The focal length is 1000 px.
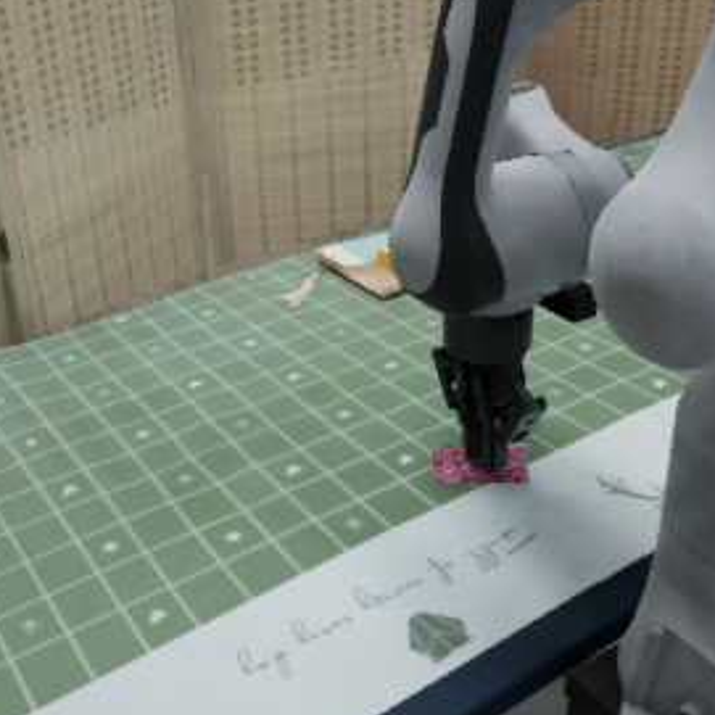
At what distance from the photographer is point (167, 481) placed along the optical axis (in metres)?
0.954

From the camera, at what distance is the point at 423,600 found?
820 millimetres

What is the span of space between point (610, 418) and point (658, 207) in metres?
0.569

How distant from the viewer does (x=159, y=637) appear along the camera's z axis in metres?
0.781

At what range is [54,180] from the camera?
1.236m

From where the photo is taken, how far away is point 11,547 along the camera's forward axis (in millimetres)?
870

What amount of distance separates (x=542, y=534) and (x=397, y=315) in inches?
16.44

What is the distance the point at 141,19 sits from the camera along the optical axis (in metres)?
1.327

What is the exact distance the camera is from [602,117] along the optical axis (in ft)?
6.580

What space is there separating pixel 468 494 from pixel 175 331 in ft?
1.494

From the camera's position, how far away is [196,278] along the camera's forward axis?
1583 millimetres

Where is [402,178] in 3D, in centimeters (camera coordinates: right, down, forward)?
(6.6, -28.7, 162.3)

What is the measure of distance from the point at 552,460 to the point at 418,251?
360 mm

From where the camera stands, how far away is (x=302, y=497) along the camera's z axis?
0.933 m

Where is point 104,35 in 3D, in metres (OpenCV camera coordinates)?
(-0.332, -0.422, 1.266)

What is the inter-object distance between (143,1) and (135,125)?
0.548 ft

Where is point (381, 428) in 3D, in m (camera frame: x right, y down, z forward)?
(0.020, 0.071, 1.029)
